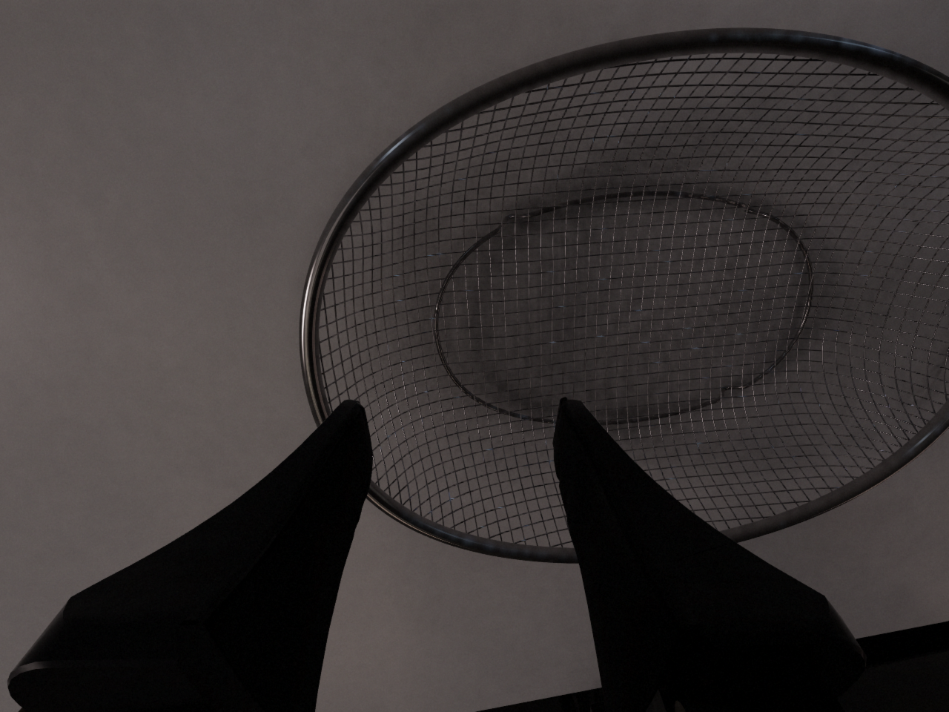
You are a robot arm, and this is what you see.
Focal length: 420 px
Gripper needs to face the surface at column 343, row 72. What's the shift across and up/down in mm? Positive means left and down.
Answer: [+55, -91]
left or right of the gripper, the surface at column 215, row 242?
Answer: left
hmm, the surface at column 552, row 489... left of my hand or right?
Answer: right
